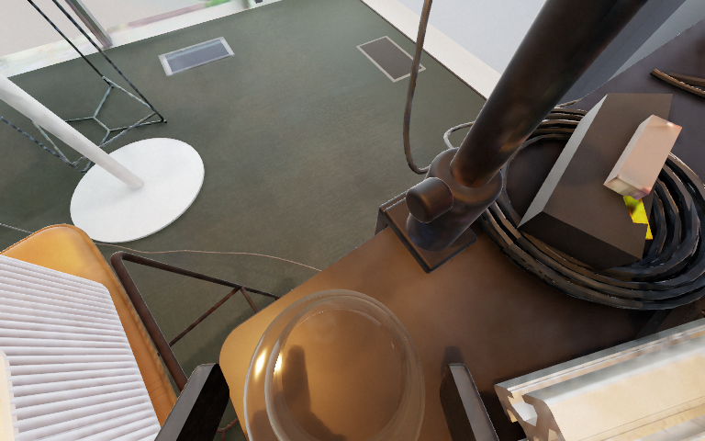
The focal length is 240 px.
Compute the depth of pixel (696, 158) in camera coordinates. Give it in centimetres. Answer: The depth is 20.5 centimetres.
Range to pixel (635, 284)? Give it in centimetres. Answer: The depth is 14.2 centimetres.
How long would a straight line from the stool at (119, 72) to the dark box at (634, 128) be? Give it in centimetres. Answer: Looks like 169.9 centimetres.
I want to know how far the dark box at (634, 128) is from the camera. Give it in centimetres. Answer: Close to 16.5 centimetres.
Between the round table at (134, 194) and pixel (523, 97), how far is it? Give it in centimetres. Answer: ~151.4 centimetres
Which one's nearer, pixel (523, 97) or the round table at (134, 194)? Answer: Pretty sure it's pixel (523, 97).
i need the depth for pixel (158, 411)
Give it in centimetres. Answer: Approximately 22.1 centimetres.
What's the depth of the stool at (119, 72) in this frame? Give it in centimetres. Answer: It's 111.8 centimetres away.
